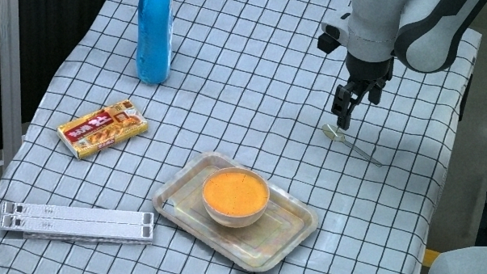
how long is the thing, the yellow snack box at (77,135)
Give it in cm. Tell me briefly. -> Maybe 15cm.
Calculate the distance from the long white slab at (140,227) to the spoon at (326,129). Give it in cm. Answer in a sentence. -> They're about 42cm apart.
What is the real-world size of the long white slab at (140,227) at its longest (cm)? Tell me briefly. -> around 26cm
I'd like the distance from the camera to the spoon at (326,129). Give it in cm. Tell me briefly. -> Roughly 303cm.
